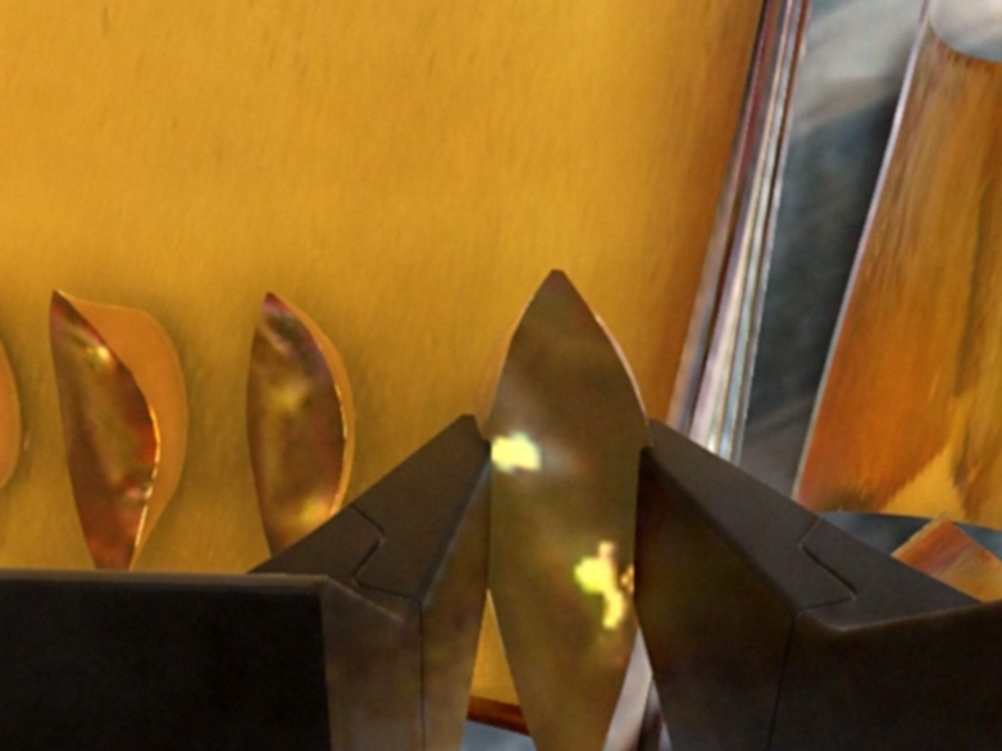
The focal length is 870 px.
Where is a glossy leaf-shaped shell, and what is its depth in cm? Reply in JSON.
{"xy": [541, 491], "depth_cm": 9.8}
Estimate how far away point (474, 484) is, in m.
0.085
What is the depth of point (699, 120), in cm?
17.0
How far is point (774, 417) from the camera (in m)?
0.213
